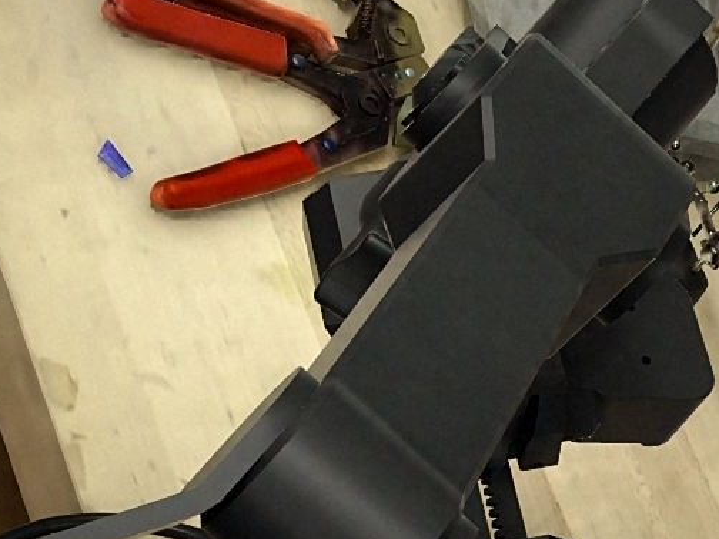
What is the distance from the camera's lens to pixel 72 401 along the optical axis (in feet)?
3.144

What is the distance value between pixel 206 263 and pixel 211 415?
7.4 cm

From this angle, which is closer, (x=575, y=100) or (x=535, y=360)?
(x=535, y=360)

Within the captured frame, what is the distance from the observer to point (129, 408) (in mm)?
971

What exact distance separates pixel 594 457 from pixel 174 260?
0.212 meters

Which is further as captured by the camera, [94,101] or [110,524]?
[94,101]

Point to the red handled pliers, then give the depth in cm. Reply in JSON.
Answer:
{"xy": [355, 109], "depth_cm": 111.2}

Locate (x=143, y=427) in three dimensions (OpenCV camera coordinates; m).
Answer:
(-0.085, 0.062, 0.970)

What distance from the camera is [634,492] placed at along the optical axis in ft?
3.585

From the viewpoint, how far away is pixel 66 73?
1.045m

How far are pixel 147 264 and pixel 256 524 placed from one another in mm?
542

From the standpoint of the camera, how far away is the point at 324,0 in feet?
3.789

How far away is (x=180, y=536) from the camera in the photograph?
36.43 inches

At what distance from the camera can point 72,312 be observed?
3.217 ft

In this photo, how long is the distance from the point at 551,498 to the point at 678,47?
1.253ft

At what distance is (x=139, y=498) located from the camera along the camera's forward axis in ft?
3.120

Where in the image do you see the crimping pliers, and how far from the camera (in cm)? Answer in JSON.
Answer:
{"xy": [380, 26], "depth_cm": 115.3}

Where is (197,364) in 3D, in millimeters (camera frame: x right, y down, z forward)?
(-65, 38, 1000)
